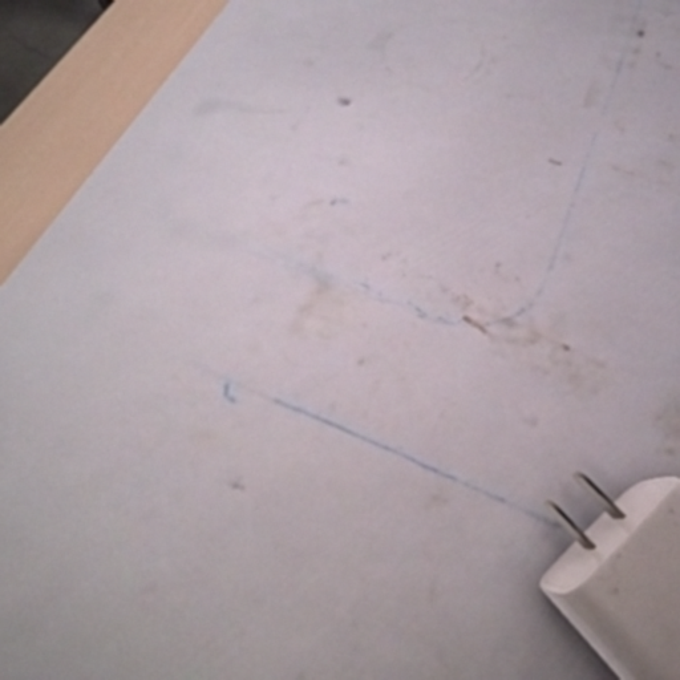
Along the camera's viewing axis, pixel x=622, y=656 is 0.112 meters out.
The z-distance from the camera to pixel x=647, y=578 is 0.114 meters.
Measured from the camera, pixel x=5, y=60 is 1.277 meters away.
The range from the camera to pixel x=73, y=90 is 0.260 meters.
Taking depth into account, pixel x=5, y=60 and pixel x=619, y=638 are 1.757 meters apart.
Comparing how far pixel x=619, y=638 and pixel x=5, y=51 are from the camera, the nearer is pixel x=619, y=638.
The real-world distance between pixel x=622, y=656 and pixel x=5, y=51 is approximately 1.793 meters.
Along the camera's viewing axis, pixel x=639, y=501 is 0.131 meters out.
